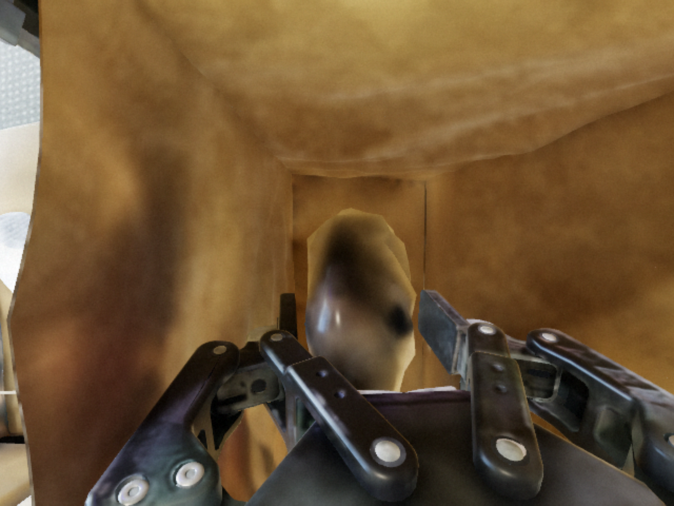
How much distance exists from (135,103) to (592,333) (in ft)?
0.78

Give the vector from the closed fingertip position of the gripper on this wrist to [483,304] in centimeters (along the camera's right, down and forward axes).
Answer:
(11.5, 1.8, 13.2)

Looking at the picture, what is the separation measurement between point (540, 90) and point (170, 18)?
0.12 meters

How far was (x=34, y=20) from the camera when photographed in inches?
17.43

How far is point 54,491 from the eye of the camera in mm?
61

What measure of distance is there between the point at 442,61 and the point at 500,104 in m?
0.06

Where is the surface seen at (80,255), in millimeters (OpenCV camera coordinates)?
(-49, 1, 63)

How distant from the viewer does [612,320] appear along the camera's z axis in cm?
19.1

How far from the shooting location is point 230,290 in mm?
173

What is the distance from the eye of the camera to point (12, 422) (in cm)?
52.3

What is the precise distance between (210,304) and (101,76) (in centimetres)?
11.0

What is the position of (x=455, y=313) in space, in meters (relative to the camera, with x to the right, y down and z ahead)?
(0.047, 0.024, 0.143)

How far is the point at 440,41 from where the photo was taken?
8.1 centimetres

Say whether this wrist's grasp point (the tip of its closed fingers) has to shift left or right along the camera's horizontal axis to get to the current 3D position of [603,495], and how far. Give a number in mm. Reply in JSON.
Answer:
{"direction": "right", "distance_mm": 42}

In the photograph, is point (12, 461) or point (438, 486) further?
point (12, 461)

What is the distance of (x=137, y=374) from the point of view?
0.290 ft

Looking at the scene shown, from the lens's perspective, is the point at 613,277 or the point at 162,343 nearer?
the point at 162,343

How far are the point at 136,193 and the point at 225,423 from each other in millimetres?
77

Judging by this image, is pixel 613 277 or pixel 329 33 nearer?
pixel 329 33

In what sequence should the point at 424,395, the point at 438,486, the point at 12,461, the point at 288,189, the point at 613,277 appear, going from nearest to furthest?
the point at 438,486
the point at 424,395
the point at 613,277
the point at 288,189
the point at 12,461

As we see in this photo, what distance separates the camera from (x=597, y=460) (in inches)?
3.12

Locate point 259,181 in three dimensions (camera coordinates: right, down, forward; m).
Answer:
(-0.048, -0.043, 0.206)

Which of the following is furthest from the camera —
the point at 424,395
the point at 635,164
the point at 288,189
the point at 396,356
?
the point at 288,189

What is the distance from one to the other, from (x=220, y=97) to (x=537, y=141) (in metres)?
0.16

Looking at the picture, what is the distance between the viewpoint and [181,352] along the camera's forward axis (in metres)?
0.12

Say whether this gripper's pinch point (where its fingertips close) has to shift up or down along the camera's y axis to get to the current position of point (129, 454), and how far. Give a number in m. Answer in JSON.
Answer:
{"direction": "down", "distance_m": 0.018}

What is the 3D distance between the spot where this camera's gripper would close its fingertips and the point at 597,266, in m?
0.13
